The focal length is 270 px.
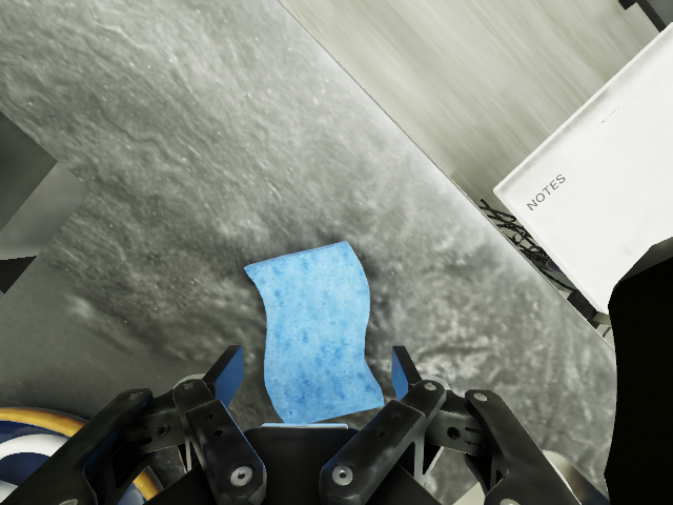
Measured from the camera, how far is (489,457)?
0.346 feet

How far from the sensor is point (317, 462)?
0.082 meters

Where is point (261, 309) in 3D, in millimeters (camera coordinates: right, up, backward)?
(-55, -42, -199)

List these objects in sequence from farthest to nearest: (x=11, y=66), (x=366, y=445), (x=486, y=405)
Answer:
1. (x=11, y=66)
2. (x=486, y=405)
3. (x=366, y=445)

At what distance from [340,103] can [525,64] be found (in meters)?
1.207

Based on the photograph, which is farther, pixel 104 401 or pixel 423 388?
pixel 104 401

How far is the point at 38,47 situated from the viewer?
17.5cm

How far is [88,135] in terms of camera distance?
7.16 inches

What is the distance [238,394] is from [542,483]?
0.192m

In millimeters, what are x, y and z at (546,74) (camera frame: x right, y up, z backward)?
(764, 649, -997)

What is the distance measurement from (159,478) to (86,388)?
0.090 metres

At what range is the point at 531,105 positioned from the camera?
101.0 centimetres

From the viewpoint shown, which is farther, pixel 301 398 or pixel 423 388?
pixel 301 398

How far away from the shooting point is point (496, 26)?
3.196ft

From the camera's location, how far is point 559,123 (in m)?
1.020

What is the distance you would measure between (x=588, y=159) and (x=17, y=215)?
0.814 meters

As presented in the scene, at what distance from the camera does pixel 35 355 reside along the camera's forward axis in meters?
0.200

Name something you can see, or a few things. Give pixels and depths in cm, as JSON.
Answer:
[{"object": "blue sponge", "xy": [312, 317], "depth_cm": 17.7}]
